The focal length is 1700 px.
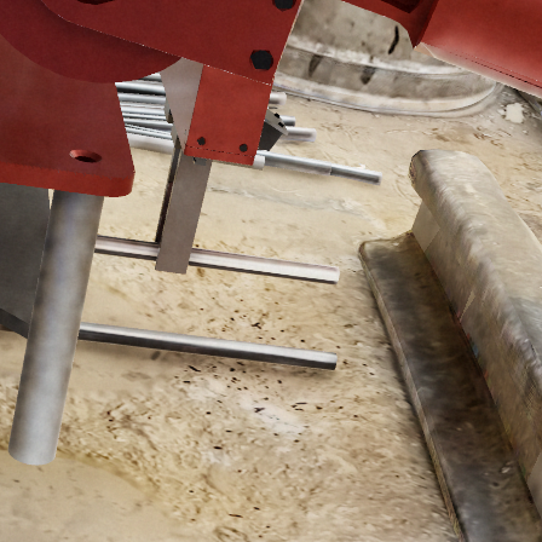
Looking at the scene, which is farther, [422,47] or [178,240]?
[178,240]

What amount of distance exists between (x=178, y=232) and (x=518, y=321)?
8.93 inches

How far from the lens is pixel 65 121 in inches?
27.29

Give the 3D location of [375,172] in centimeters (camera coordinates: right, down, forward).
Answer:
(9.1, -8.6, 147.8)

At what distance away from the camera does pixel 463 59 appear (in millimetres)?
485

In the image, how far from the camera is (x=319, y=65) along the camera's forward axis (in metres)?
1.643

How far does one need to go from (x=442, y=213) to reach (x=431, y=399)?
0.177 m

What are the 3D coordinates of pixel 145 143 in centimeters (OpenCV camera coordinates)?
(-10.4, -10.6, 141.9)

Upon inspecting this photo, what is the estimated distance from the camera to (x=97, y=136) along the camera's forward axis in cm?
68.6

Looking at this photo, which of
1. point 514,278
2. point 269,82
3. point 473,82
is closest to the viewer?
point 269,82

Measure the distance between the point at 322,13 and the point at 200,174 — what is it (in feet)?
1.907

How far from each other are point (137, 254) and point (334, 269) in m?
0.134

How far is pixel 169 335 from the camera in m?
1.107

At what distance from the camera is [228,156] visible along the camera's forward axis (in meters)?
1.006

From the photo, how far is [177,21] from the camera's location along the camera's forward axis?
393 millimetres

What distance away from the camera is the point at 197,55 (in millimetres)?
396

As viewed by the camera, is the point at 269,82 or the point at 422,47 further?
the point at 422,47
